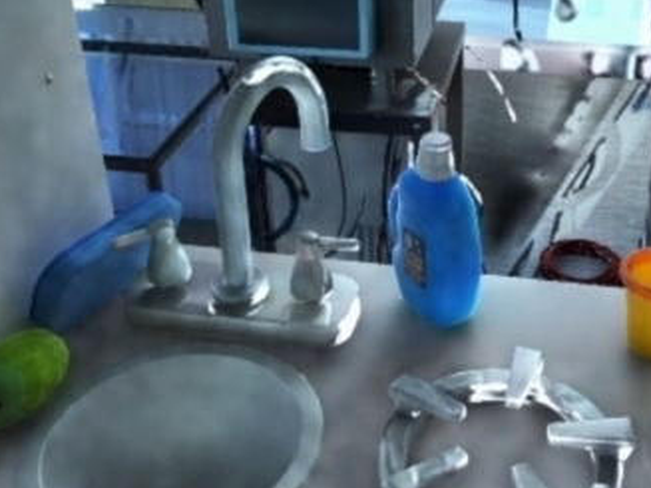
please estimate depth for point (454, 415)
A rough figure will do. Tell me briefly. Answer: 0.52 meters or so.
Given the sink basin seen at (162, 445) and point (367, 216), return the one closer to the camera. Tell me briefly. Answer: the sink basin seen at (162, 445)
how far away is the blue soap bottle seen at (440, 269) from the camera in this shot
A rough figure will do. Tell me briefly. Answer: Around 0.59 meters.
